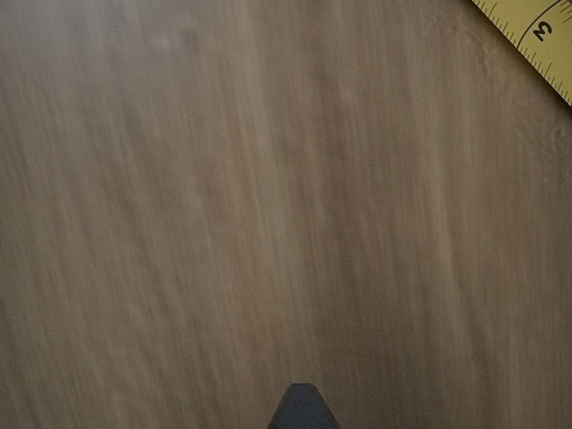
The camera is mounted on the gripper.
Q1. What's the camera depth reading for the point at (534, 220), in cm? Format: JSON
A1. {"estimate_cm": 22.2}

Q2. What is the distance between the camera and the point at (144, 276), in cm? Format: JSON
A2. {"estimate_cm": 20.7}

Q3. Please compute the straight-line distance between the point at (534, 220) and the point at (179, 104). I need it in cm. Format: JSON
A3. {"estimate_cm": 12.1}

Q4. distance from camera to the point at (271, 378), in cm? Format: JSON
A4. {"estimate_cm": 22.4}

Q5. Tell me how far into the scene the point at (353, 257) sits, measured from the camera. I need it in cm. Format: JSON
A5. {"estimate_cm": 21.6}

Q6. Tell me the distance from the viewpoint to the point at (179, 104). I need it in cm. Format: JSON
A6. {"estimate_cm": 19.3}

